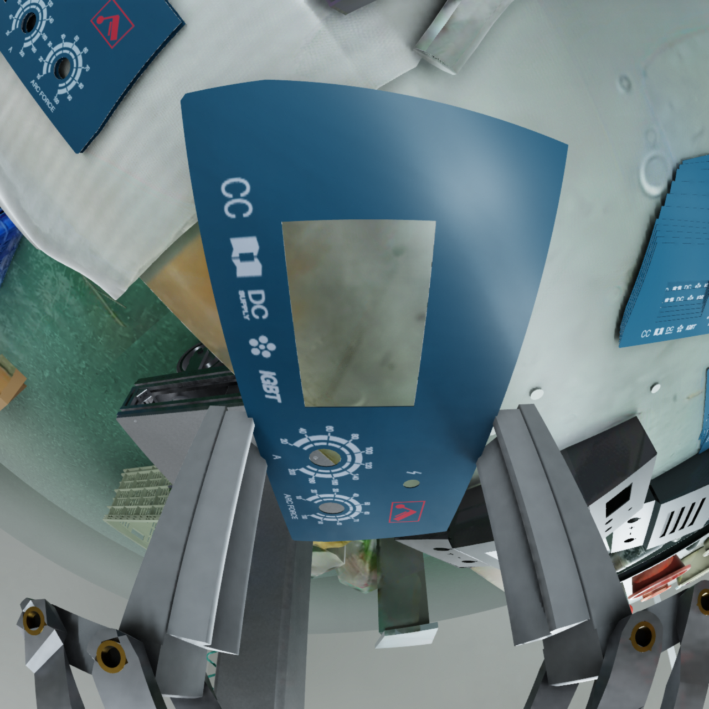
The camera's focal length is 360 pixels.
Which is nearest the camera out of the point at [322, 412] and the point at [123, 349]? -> The point at [322, 412].
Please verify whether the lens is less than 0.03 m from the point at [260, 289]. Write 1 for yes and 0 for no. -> 0
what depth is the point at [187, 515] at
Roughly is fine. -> Roughly 0.06 m.
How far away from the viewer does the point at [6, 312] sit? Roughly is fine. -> Roughly 1.00 m.
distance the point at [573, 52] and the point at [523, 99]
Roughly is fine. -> Roughly 0.03 m.
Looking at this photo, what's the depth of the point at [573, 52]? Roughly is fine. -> Roughly 0.08 m.
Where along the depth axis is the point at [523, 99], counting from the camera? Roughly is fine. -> Roughly 0.10 m.
